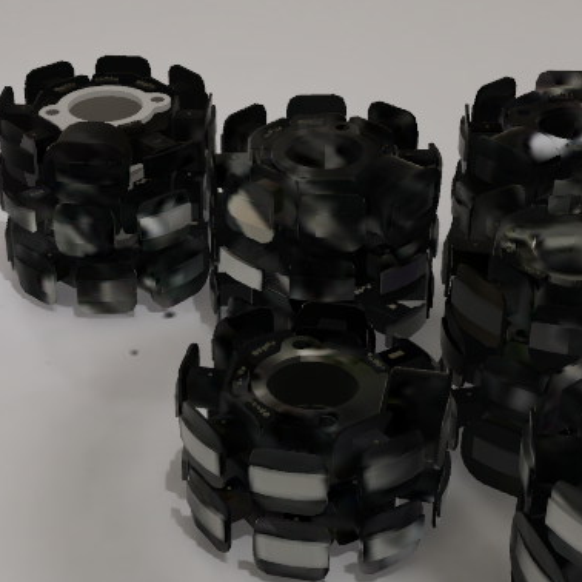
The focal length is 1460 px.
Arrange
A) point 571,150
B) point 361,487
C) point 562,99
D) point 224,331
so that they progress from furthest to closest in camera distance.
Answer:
point 562,99 > point 571,150 > point 224,331 > point 361,487

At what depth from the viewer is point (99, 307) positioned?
22.08 inches

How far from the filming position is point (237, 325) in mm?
478

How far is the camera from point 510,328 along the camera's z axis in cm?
47.8

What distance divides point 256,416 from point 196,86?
0.19 meters

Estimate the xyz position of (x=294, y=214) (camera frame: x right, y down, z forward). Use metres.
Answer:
(0.001, -0.027, 0.513)

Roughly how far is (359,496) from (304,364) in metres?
0.06

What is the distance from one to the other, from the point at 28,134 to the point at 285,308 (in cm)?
11.4

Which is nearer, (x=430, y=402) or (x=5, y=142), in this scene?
(x=430, y=402)

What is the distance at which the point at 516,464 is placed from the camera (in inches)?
18.46

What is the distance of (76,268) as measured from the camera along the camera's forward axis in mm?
568

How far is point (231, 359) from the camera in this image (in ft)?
1.50

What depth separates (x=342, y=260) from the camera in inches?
19.92

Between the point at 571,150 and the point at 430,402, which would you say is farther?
the point at 571,150

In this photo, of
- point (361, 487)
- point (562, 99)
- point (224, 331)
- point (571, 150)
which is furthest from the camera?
point (562, 99)

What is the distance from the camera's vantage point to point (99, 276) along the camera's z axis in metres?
0.55

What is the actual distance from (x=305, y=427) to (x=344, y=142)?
0.14 m

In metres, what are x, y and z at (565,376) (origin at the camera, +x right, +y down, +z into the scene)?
(0.076, 0.024, 0.410)

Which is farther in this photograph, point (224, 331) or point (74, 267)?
point (74, 267)

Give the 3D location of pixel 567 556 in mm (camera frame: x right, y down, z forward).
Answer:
(70, 68, 376)

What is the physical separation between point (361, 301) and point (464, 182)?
0.07 metres

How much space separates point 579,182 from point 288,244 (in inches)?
4.11

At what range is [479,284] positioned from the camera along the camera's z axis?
45.1 cm
